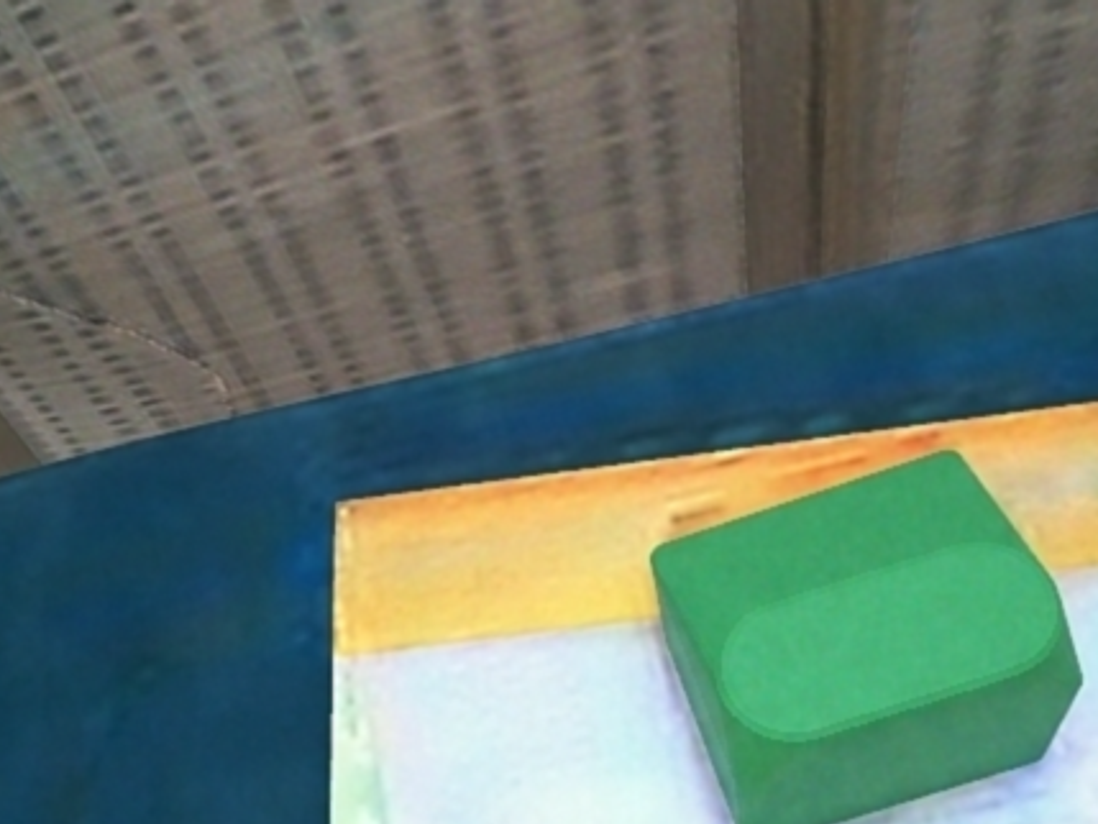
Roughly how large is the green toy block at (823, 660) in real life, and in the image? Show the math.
Physical size ≈ 7.2 cm
Endpoints: (688, 706), (1056, 583)
Apparent size = sqrt((1056 - 688)^2 + (706 - 583)^2) = 388 px
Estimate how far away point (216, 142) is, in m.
0.551
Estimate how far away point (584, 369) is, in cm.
34.0
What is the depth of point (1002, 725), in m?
0.240
